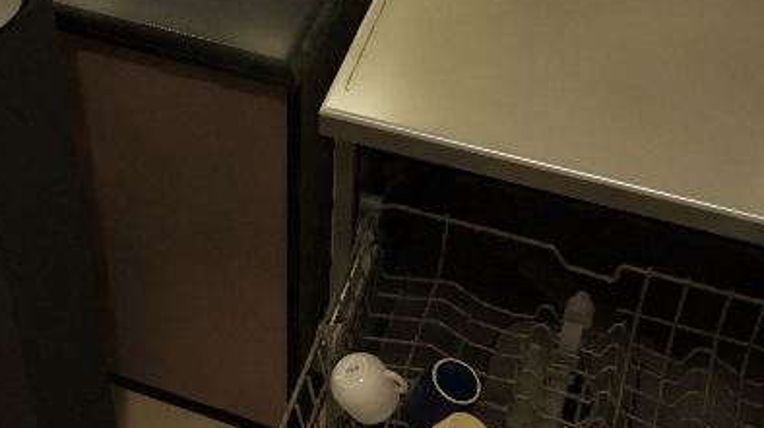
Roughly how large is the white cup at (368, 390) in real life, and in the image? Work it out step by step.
Physical size ≈ 8.1 cm
Edge pixels: (337, 366), (394, 410)
Size in the image = √((394 − 337)² + (410 − 366)²) = 72 px
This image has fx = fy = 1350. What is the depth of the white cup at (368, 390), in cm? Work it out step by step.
Distance from the camera = focal length × physical size ÷ size in the image = 1350 × 8.1 ÷ 72 = 151.9 cm
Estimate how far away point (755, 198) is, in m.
1.324
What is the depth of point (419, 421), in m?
1.481
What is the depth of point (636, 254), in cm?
214.5
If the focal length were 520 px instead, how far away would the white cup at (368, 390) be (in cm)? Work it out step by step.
Distance from the camera = focal length × physical size ÷ size in the image = 520 × 8.1 ÷ 72 = 58.5 cm
